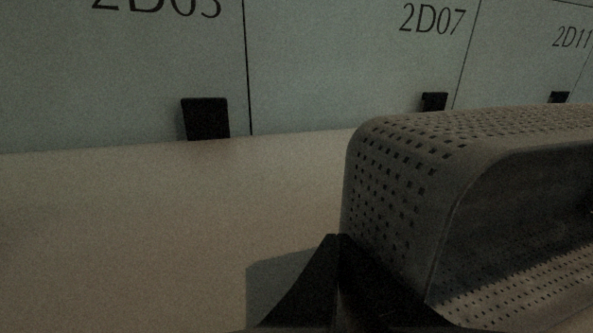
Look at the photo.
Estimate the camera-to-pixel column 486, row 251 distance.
15.7 cm
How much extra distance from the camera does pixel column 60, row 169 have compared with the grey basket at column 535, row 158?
11.4 cm
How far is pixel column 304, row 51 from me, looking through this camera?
35.7 cm
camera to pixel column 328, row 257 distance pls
8.5 cm
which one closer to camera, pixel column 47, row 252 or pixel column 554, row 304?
pixel column 554, row 304
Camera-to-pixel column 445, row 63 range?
43.5 cm
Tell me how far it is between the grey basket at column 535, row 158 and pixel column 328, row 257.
16.3 cm
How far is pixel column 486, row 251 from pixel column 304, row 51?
30.9 cm
